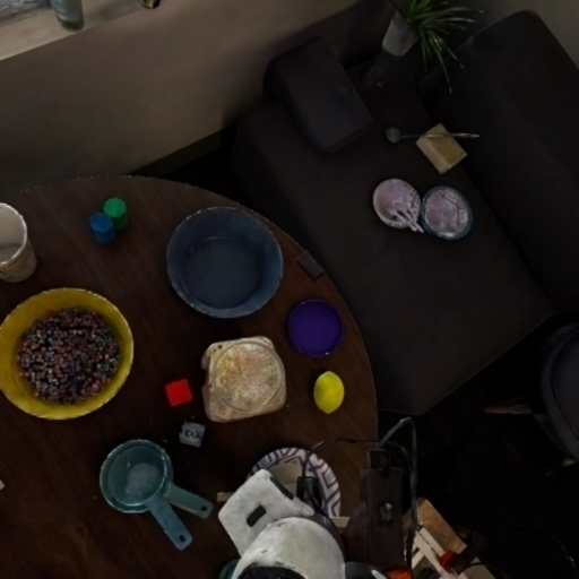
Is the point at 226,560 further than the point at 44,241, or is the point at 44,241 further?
the point at 44,241

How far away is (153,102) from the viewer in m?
1.50

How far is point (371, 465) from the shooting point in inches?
20.50

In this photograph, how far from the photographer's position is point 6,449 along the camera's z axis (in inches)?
27.33

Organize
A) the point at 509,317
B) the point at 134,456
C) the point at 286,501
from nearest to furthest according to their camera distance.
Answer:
the point at 286,501
the point at 134,456
the point at 509,317

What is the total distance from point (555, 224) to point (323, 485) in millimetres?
1232

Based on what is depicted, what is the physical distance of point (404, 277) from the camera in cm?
164.8

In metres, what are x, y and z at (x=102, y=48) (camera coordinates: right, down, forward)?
(-0.433, -0.559, 1.178)

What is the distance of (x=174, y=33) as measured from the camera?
4.205 ft

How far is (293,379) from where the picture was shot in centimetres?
80.7

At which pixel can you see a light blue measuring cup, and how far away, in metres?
(147, 466), 0.716 metres

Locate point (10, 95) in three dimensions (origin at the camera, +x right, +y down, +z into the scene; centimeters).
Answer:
(-62.5, -43.5, 114.3)

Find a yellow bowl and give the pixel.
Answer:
(37,308)

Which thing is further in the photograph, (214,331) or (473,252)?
(473,252)

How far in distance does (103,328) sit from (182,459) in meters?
0.22

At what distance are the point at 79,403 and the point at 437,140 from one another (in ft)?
4.76

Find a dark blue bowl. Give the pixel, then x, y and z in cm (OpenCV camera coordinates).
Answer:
(247, 259), at (-7.0, -4.9, 83.5)

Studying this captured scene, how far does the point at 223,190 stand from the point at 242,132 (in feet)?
1.19

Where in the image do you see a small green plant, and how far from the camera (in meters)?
(404,37), 1.499 meters

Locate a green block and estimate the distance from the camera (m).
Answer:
[113,212], 0.747 m

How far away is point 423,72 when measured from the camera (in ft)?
6.12

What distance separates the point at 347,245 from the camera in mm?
1628
